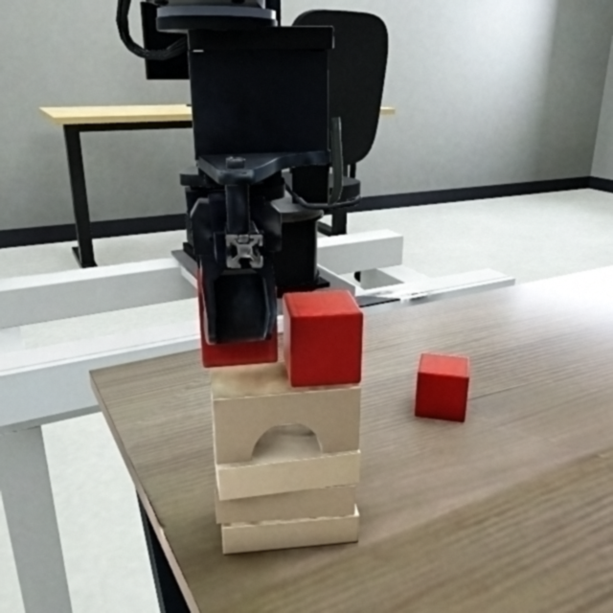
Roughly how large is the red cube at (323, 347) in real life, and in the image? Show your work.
Physical span ~ 4.0 cm
Edges: (322, 291), (324, 384)
Span in pixels = sqrt((324 - 322)**2 + (384 - 291)**2) = 93 px
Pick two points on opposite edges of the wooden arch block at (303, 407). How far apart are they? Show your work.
Physical span ~ 6.0 cm
Edges: (212, 416), (360, 403)
Span in pixels = sqrt((360 - 212)**2 + (416 - 403)**2) = 149 px
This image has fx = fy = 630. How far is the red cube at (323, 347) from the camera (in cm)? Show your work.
Depth = focal length * physical span / span in pixels = 630 * 4.0 / 93 = 27.1 cm
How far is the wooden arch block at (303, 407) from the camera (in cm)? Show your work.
Depth = focal length * physical span / span in pixels = 630 * 6.0 / 149 = 25.4 cm
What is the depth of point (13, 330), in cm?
63.2
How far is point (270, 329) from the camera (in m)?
0.226
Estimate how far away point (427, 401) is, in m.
0.377
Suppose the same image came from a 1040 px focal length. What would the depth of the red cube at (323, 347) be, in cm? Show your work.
Depth = focal length * physical span / span in pixels = 1040 * 4.0 / 93 = 44.7 cm
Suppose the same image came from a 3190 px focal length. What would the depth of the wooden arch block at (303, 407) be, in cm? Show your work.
Depth = focal length * physical span / span in pixels = 3190 * 6.0 / 149 = 128.5 cm
